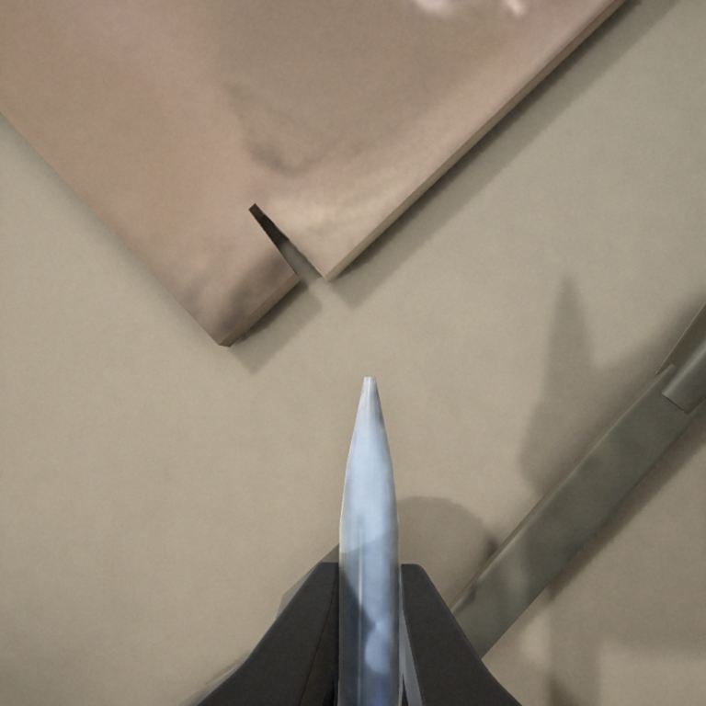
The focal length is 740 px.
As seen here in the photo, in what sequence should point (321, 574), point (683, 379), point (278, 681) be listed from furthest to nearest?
1. point (683, 379)
2. point (321, 574)
3. point (278, 681)

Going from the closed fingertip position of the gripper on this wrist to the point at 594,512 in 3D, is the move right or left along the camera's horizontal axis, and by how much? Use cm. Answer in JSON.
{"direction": "right", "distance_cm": 4.7}

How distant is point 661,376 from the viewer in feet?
0.493

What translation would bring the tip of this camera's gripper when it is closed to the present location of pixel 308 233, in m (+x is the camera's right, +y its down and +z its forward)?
(-0.012, -0.062, 0.043)

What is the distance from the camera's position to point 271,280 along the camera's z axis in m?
0.156

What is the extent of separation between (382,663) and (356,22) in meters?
0.125

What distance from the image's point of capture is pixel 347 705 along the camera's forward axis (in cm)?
10.6

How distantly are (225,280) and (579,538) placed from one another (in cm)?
9.1

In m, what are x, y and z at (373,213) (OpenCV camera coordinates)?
(0.004, -0.029, 0.155)

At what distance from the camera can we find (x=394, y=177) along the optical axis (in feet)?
0.509

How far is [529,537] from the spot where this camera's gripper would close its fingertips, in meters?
0.054

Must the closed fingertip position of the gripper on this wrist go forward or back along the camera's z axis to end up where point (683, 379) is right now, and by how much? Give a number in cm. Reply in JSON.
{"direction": "forward", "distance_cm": 3.5}

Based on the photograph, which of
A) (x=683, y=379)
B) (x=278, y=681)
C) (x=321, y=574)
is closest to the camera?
(x=278, y=681)

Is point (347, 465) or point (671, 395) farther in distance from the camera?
point (671, 395)

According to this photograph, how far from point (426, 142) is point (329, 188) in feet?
0.073

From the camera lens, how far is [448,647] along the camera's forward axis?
8.1 centimetres

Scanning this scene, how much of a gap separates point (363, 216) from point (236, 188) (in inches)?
1.09

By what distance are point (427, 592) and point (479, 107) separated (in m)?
0.102

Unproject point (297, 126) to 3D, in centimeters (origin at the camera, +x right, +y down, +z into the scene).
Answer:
(-1.2, -4.8, 15.7)

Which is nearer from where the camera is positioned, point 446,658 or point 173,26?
point 446,658

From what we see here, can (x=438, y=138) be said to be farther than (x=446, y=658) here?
Yes

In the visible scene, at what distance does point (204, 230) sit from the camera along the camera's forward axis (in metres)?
0.157

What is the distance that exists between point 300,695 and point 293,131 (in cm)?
11.7

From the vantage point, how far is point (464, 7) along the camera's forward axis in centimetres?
15.6

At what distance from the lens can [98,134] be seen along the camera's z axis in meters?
0.159

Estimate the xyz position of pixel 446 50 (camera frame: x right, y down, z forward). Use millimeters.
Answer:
(20, -64, 155)

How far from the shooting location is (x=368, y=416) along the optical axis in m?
0.109
